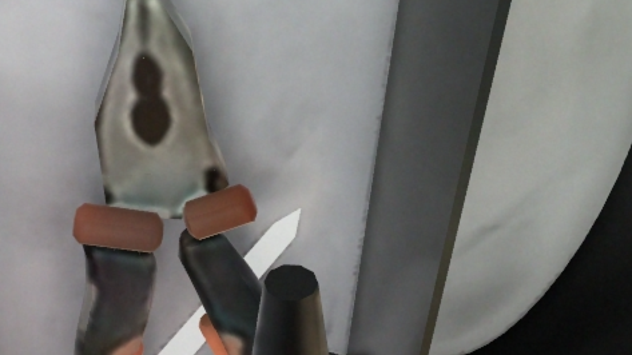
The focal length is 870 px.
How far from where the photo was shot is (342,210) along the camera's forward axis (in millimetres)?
217

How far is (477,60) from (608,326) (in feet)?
0.37

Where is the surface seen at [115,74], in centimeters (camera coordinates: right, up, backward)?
(-4.0, 2.0, -17.0)

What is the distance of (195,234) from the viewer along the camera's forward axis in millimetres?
190

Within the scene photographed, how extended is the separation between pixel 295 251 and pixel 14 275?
0.230 feet

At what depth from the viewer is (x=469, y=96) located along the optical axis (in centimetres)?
14.4

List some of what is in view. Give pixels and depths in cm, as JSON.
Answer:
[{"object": "black rod", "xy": [291, 352], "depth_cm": 8.8}, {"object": "pliers", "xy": [144, 186], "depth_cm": 19.0}]

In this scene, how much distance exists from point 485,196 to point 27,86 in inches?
4.50

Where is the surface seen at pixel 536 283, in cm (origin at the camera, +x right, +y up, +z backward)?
(6.2, -3.0, -24.6)

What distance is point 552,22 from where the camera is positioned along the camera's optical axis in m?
0.19

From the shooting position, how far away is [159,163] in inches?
7.35

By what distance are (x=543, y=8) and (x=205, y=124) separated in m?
0.08

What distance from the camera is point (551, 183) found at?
22.3cm

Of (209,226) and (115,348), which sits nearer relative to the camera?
(209,226)

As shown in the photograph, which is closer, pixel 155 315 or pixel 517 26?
pixel 517 26

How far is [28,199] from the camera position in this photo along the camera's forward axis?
0.651 ft

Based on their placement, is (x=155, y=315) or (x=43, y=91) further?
(x=155, y=315)

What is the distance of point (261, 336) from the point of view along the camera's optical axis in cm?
8.9
